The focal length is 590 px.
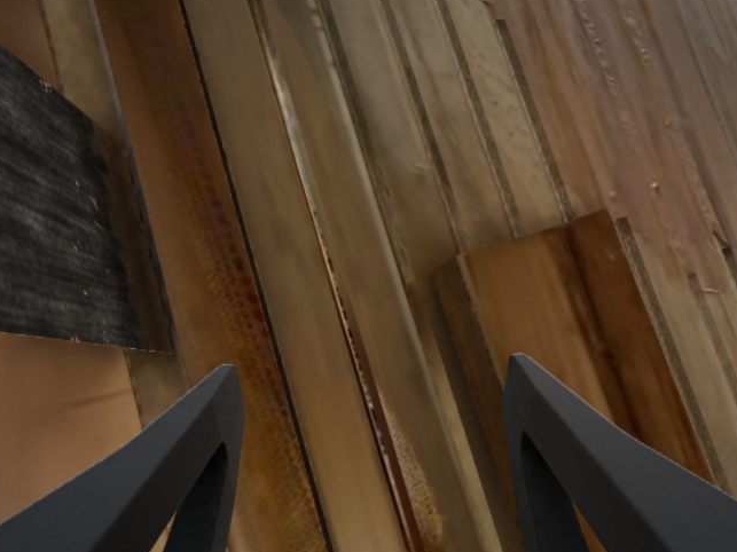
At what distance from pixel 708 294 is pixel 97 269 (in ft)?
0.91

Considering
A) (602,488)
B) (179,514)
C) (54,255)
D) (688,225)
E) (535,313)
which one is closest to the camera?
(602,488)

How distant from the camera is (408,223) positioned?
0.25 m

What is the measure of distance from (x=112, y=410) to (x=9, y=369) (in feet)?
0.11

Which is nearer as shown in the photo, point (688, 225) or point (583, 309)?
point (583, 309)

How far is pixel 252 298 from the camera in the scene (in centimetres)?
21.4

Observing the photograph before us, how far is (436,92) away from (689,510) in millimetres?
238

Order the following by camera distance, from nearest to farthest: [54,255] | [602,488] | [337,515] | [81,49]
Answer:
[602,488], [54,255], [337,515], [81,49]

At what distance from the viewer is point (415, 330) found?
0.773 feet

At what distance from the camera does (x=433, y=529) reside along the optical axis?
0.21 metres

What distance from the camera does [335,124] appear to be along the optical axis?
250 mm

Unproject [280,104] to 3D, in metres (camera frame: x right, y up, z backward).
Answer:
(-0.036, 0.071, -0.247)

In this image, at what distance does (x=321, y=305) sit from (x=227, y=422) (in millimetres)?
122

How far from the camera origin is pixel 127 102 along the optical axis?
8.69 inches

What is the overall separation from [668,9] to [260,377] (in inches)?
12.32

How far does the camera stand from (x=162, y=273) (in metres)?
0.21

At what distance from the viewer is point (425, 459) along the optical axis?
0.22m

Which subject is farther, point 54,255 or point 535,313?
point 535,313

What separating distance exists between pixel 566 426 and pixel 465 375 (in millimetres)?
157

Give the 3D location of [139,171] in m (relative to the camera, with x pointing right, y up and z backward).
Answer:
(-0.082, 0.037, -0.215)

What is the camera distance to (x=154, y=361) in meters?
0.24

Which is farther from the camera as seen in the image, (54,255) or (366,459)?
(366,459)

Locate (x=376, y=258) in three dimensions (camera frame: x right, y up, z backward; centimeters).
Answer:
(0.3, 0.7, -23.9)
